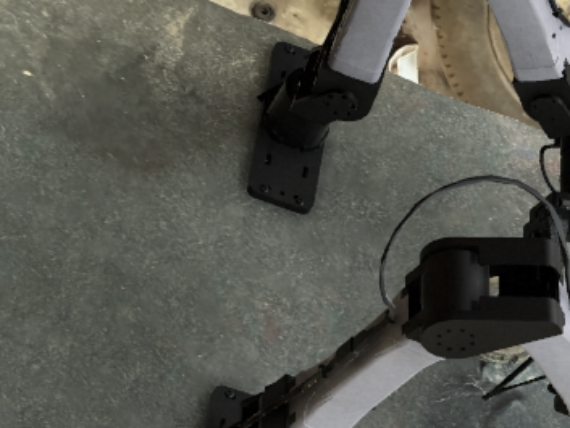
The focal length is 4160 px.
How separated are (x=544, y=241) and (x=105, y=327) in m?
0.519

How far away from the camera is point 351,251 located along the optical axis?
419.4 cm

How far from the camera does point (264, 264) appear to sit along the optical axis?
163.21 inches

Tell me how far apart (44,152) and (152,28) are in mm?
214

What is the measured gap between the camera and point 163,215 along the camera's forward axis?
13.562 feet

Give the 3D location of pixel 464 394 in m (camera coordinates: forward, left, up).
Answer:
(4.146, -0.179, -0.180)

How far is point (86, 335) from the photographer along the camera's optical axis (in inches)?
158.30

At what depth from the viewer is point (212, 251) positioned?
4131mm

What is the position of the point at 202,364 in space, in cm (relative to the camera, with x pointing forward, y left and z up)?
(405.1, 8.0, -14.6)

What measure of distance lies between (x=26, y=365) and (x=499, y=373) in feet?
1.653

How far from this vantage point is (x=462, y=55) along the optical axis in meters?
4.651

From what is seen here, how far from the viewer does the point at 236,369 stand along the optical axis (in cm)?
406.3

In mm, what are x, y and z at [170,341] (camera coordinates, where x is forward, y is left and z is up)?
(4052, 112, -124)

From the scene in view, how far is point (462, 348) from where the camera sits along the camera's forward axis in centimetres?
370.8

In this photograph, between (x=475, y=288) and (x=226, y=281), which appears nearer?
(x=475, y=288)

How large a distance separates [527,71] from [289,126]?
282mm

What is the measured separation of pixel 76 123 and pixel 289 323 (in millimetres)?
294

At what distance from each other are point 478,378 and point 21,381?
0.487 m

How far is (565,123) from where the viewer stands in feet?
13.385

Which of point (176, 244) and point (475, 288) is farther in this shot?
point (176, 244)
